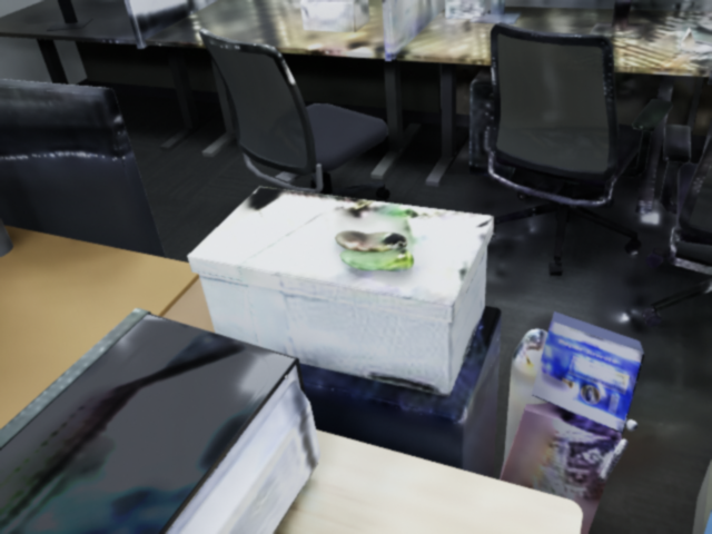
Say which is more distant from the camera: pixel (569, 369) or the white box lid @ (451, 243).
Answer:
Pixel (569, 369), it's more distant.
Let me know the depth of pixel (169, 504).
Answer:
It's roughly 75 cm from the lens.
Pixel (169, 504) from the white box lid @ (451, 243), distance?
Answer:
Best guess: 72 cm.
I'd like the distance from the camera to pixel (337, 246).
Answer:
The depth is 129 cm.
